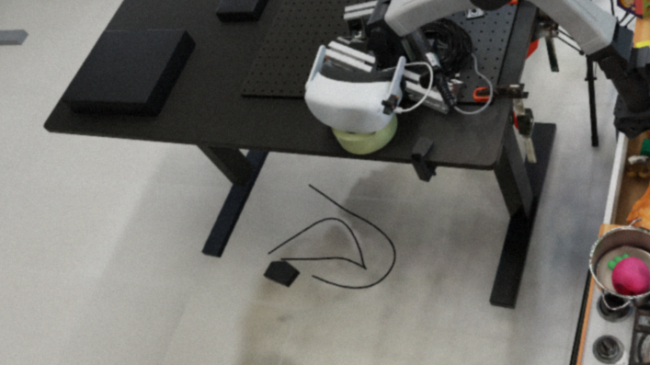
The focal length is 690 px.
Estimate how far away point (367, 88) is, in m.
1.32
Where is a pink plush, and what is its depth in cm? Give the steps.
Pixel: (629, 278)
Endpoints: (611, 279), (649, 270)
Span in pixels = √((649 − 611)² + (279 − 270)²) = 39 px
True span ≈ 6.3 cm
Distance from the camera = focal length × true span / span in pixels = 690 × 6.3 / 39 = 111.5 cm
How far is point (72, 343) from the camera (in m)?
2.30
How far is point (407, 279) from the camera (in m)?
2.04
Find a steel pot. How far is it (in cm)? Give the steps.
Pixel: (632, 238)
Endpoints: (615, 228), (647, 303)
Span in pixels = √((647 − 615)² + (303 − 228)²) = 82 px
True span ≈ 13.5 cm
Distance from the camera = focal length × true span / span in pixels = 690 × 13.5 / 82 = 113.6 cm
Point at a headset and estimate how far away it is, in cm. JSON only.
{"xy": [329, 103], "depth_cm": 132.7}
